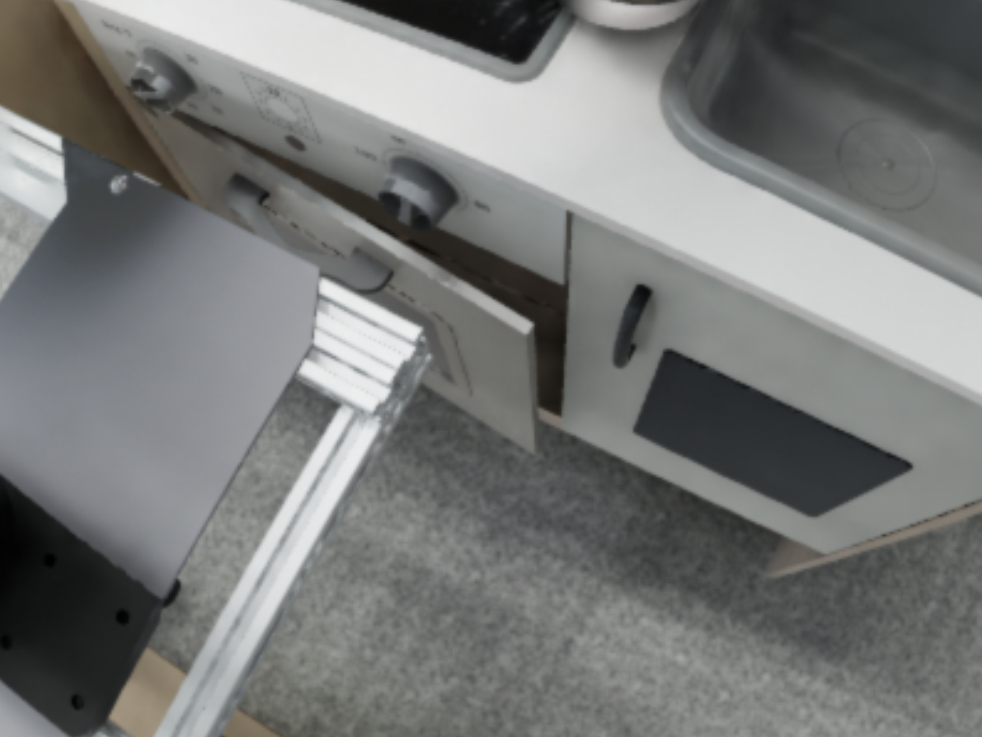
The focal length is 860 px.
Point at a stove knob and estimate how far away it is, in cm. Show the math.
Position in the image: (406, 184)
Edges: (386, 175), (445, 214)
Apparent span = √((445 - 386)² + (214 - 175)²) = 71 px
Real span ≈ 3.6 cm
Distance = focal length · real span / apparent span = 860 · 3.6 / 71 = 43.6 cm
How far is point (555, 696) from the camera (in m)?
0.902
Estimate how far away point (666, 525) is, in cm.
97.4
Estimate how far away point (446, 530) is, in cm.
97.7
